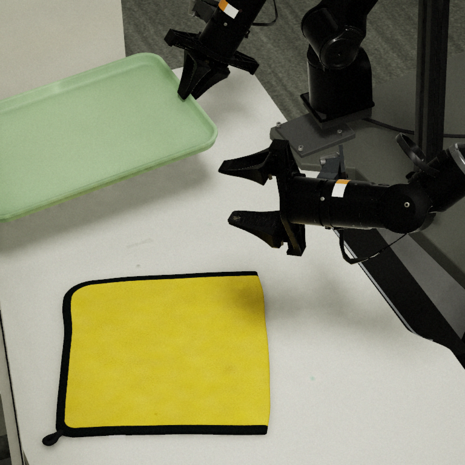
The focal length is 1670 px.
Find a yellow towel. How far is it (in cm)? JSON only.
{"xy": [111, 370], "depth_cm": 226.1}
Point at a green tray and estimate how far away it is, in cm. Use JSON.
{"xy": [140, 115], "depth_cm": 247.3}
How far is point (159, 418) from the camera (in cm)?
219.2
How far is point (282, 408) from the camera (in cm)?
221.0
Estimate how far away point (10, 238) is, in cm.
248.4
